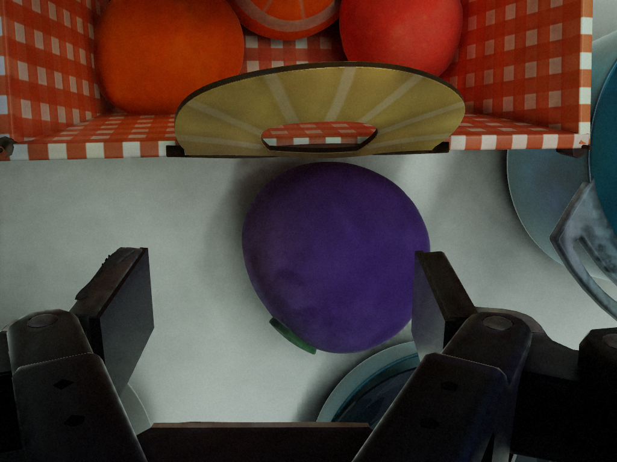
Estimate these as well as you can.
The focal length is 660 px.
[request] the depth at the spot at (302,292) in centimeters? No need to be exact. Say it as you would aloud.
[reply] Twenty-four centimetres
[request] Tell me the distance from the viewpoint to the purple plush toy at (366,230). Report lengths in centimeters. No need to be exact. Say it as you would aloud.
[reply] Twenty-four centimetres
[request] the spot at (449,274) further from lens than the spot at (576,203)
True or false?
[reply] False
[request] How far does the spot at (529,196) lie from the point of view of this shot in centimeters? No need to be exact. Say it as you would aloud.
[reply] Twenty-eight centimetres
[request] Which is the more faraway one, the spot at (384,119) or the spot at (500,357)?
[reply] The spot at (384,119)
